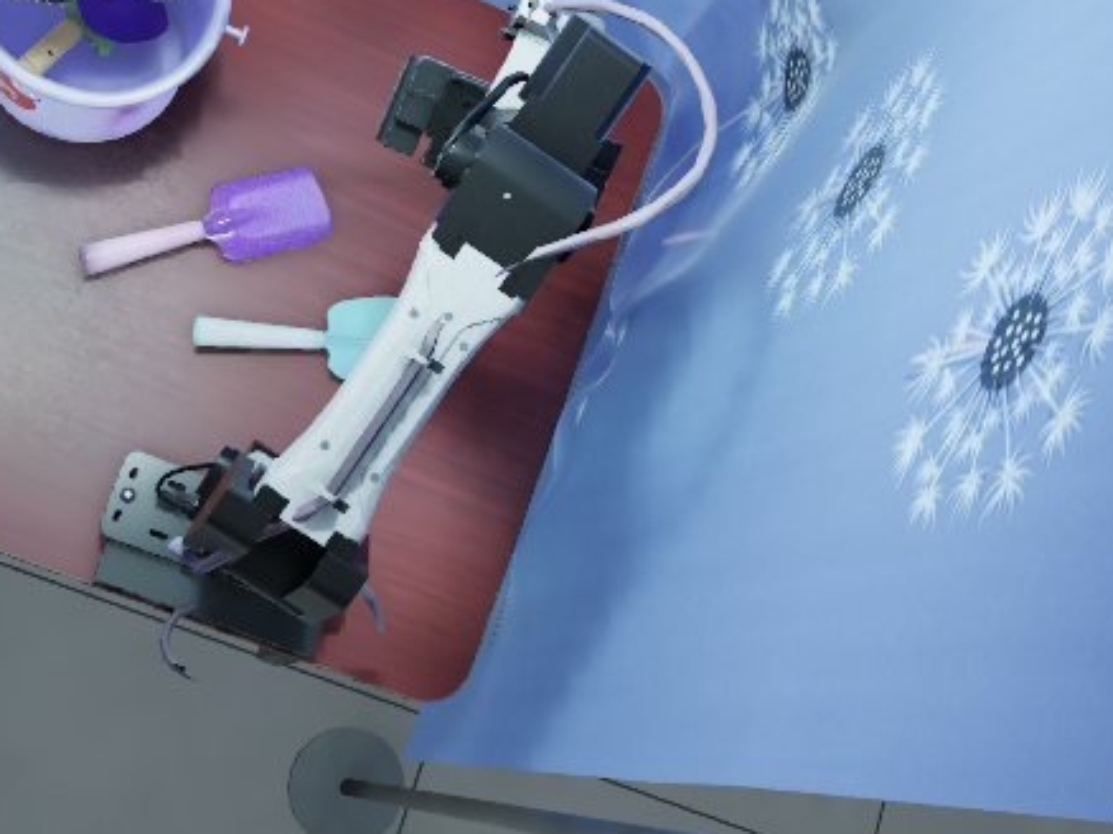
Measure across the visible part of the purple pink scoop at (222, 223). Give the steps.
Physical size ≈ 20.7 cm
Edge pixels: (79, 253), (324, 202)
Size in the image = √((324 - 79)² + (253 - 202)²) = 250 px
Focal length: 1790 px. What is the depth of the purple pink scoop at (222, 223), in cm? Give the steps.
Depth = focal length × physical size / size in the image = 1790 × 20.7 / 250 = 148.2 cm
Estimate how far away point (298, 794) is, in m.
2.113
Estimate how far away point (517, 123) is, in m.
1.002
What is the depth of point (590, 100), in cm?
99.9
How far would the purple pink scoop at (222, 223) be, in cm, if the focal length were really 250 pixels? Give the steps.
Depth = focal length × physical size / size in the image = 250 × 20.7 / 250 = 20.7 cm
